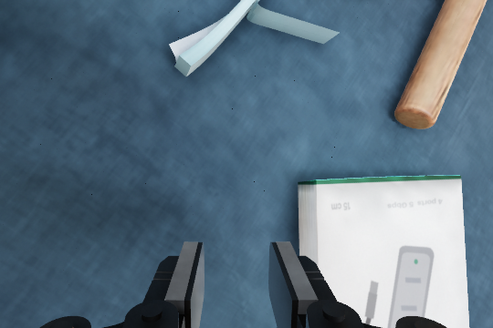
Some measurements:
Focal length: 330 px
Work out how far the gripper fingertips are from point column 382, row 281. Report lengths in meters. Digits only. 0.128
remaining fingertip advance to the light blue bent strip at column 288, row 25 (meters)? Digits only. 0.116
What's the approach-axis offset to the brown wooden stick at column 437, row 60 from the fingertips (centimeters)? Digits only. 12.7
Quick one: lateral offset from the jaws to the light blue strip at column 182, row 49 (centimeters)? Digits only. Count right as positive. -2.9
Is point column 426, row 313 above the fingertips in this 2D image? no
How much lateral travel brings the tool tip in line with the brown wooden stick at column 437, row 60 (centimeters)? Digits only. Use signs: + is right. 13.8
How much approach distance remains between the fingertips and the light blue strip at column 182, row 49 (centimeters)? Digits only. 9.1
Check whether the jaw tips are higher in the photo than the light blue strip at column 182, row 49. no
